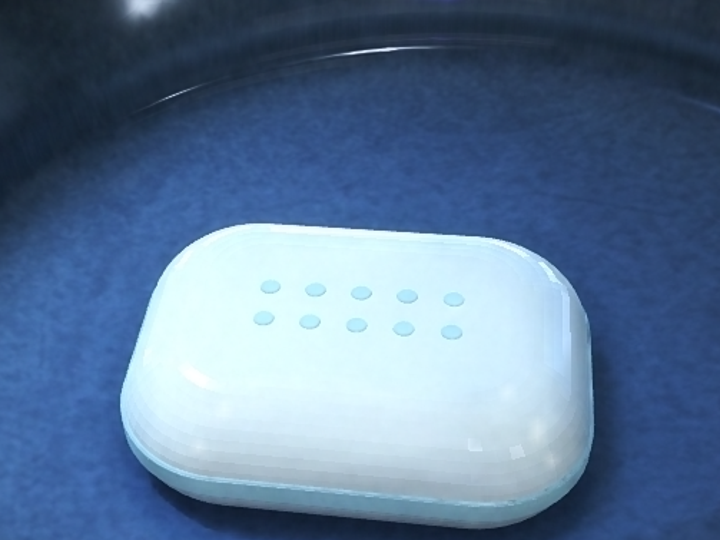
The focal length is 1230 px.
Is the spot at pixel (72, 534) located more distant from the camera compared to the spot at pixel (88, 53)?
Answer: no
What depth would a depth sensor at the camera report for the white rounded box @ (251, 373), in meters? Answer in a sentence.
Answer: In this image, the depth of the white rounded box @ (251, 373) is roughly 0.151 m.
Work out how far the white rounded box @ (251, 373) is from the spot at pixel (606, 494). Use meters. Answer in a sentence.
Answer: The real-world distance between the white rounded box @ (251, 373) and the spot at pixel (606, 494) is approximately 0.047 m.
